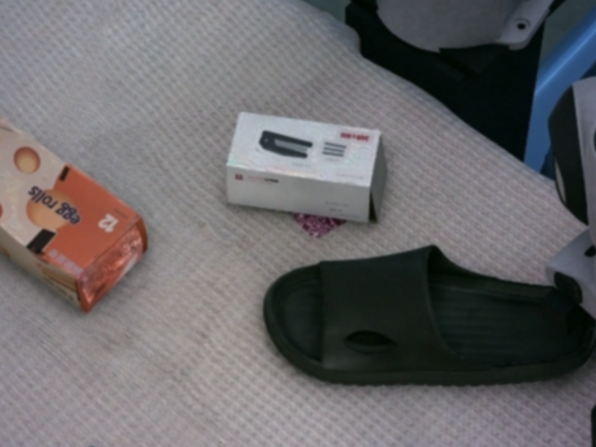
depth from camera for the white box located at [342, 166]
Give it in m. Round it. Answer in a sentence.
The distance from the camera to the white box located at [342, 166] is 1.6 m.

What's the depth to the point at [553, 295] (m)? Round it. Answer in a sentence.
Relative to the camera, the point at [553, 295] sits at a depth of 1.4 m.

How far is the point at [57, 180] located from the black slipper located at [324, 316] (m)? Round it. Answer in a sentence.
Measured in 3D, the distance from the point at [57, 180] to the black slipper located at [324, 316] is 0.3 m.

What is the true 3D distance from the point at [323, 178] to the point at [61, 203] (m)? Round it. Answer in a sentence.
The real-world distance between the point at [323, 178] and the point at [61, 203] is approximately 0.2 m.

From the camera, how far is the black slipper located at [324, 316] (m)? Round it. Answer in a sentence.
Measured from the camera, the black slipper located at [324, 316] is 1.5 m away.

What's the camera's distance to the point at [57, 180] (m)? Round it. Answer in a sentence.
The point at [57, 180] appears at a camera distance of 1.6 m.

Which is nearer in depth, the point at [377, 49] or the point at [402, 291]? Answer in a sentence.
Depth-wise, of the point at [377, 49] and the point at [402, 291], the nearer is the point at [402, 291].

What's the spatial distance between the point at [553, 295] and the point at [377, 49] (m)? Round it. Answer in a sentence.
As the crow flies, the point at [553, 295] to the point at [377, 49] is 0.5 m.

